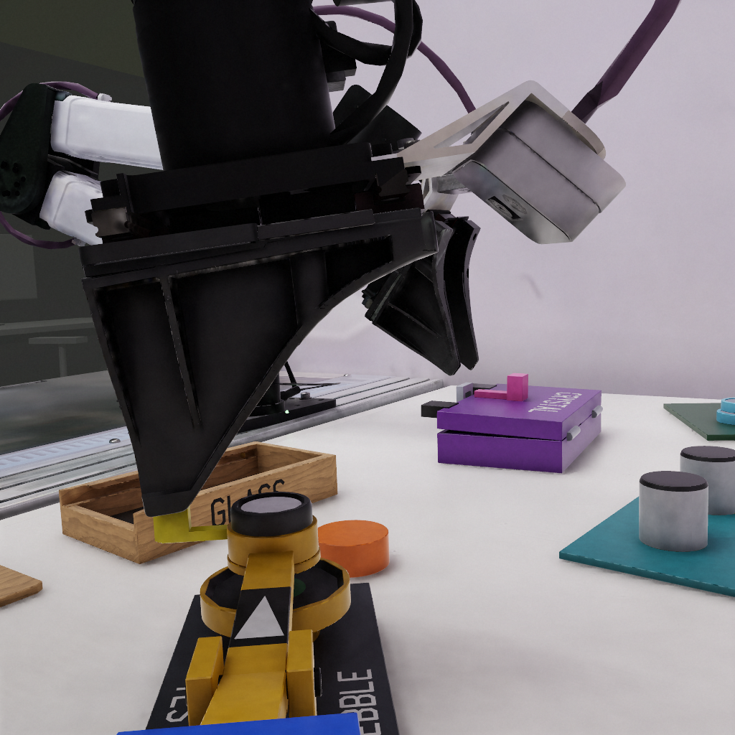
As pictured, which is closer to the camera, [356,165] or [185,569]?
[356,165]

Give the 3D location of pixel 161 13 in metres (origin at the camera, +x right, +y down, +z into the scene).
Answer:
(-0.059, -0.102, 0.214)

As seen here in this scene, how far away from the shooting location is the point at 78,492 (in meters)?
0.411

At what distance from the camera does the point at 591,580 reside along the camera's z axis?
32.2cm

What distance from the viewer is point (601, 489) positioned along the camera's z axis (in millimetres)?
455

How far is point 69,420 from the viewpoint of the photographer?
737 millimetres

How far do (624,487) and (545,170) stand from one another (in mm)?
293

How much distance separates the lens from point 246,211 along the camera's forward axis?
0.790 ft

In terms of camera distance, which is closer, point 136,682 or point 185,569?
point 136,682

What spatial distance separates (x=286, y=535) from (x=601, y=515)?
0.231 m

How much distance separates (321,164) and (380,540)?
0.189 meters

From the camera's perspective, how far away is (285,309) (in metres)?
0.226

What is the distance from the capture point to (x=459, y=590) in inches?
12.49

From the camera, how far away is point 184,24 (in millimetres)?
211

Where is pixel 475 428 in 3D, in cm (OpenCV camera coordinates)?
(7.5, 4.2, 51.5)

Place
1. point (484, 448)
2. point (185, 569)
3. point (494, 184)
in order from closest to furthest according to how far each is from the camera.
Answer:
point (494, 184), point (185, 569), point (484, 448)

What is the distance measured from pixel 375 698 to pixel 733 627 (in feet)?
0.482
